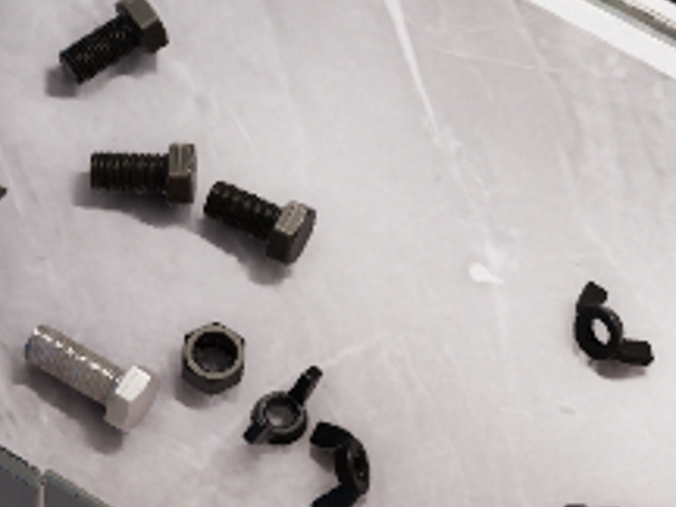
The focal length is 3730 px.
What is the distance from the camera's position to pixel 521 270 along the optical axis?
1478mm

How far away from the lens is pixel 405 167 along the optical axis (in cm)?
149.2

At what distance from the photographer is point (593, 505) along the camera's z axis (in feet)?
4.715

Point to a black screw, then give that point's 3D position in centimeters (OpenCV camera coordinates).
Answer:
(286, 248), at (-2.0, -0.2, 145.0)

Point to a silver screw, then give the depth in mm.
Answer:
(64,352), 1424 mm

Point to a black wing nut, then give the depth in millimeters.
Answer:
(336, 499), 1417 millimeters

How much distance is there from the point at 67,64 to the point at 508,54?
0.180 metres

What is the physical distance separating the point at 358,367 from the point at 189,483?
3.25 inches

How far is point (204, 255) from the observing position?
146.7 centimetres

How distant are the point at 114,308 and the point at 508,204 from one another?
6.45 inches

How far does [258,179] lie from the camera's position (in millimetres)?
1483

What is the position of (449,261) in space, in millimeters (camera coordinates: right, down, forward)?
(44, 3, 1476)

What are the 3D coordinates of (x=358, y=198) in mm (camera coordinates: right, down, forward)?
(8, -22, 1484)

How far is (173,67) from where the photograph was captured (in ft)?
4.925

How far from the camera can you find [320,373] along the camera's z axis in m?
1.430

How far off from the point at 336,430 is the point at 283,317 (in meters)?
0.056

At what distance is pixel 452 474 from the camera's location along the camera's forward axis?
1437 mm
